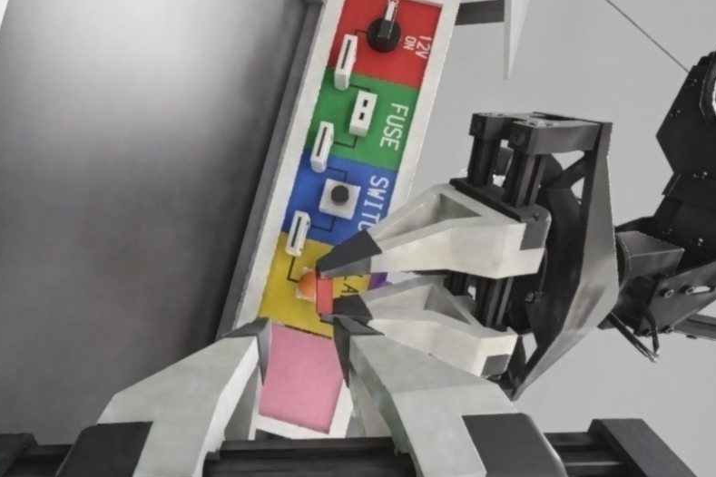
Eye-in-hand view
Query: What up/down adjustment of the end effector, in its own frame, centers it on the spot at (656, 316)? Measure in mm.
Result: 12 millimeters down
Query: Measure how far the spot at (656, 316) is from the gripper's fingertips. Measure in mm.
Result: 182 millimeters
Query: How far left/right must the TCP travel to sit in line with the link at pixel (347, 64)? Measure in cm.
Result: 3.7 centimeters to the right
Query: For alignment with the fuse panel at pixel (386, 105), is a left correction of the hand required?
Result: nope
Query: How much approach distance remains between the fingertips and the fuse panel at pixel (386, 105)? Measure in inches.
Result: 10.1 inches
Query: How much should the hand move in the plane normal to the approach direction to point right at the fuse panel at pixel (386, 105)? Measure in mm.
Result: 75 millimeters to the right / 71 millimeters up
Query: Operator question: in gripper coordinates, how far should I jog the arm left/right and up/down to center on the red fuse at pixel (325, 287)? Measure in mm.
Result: 10 millimeters to the right / 11 millimeters up
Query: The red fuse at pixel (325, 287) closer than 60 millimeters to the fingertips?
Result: yep
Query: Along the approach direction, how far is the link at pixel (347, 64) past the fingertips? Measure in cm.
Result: 24.9 centimeters
